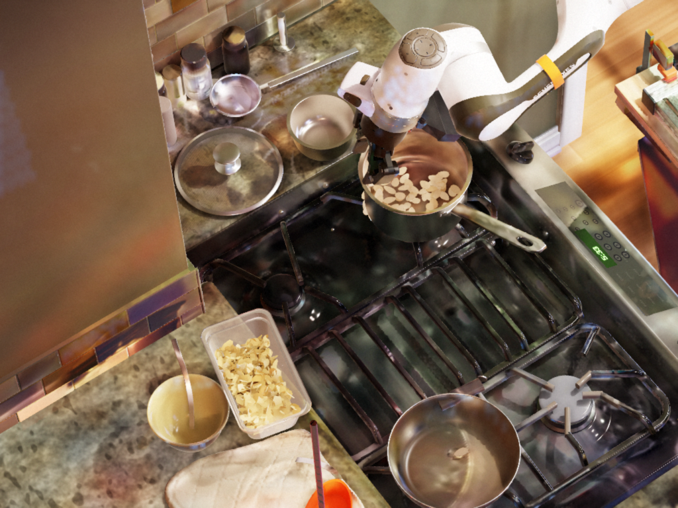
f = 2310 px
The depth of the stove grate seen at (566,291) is 3.7 m.
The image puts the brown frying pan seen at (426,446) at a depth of 3.6 m.
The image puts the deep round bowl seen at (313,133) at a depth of 4.0 m.
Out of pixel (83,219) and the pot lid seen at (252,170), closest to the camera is pixel (83,219).
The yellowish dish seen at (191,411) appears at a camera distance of 3.5 m.
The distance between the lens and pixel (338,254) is 3.9 m.
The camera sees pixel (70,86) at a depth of 3.0 m.
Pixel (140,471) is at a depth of 3.5 m.
